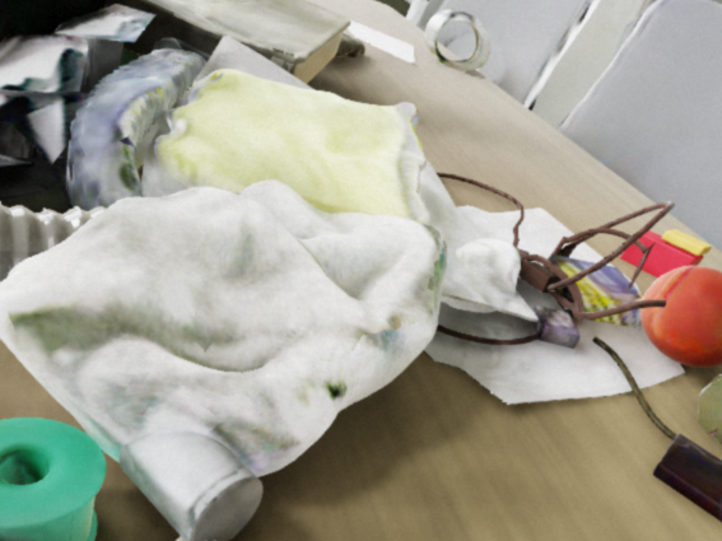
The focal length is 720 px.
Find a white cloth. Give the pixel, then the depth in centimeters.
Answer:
[310, 308], 30.3 centimeters

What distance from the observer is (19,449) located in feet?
0.77

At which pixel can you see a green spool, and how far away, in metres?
(29, 494), 0.220 metres

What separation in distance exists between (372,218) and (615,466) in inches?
7.29

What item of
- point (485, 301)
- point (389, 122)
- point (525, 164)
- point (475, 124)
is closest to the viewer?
point (485, 301)

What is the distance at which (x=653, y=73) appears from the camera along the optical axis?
3.346ft

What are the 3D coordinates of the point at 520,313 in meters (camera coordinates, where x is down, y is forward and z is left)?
(0.028, 0.447, -0.101)

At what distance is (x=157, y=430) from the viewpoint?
0.26 m

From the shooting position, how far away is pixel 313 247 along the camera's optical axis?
34.1cm

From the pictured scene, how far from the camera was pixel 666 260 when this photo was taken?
63.4 cm

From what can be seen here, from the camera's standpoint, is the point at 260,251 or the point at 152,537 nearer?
the point at 152,537

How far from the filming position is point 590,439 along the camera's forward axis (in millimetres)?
380

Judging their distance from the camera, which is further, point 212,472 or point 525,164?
point 525,164

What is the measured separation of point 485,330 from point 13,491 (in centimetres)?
29.9

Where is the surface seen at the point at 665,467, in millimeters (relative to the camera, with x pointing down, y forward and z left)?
(104, 360, -160)

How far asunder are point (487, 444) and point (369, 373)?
84mm

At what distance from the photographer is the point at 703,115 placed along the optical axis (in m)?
0.95

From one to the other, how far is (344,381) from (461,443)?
0.278 feet

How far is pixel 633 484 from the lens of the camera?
13.96 inches
